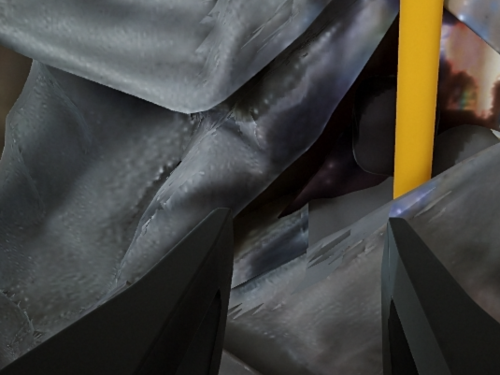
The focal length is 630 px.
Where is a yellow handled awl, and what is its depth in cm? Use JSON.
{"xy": [418, 74], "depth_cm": 17.4}
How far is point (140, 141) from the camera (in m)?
0.195
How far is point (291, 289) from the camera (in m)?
0.202
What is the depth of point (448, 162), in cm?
21.0
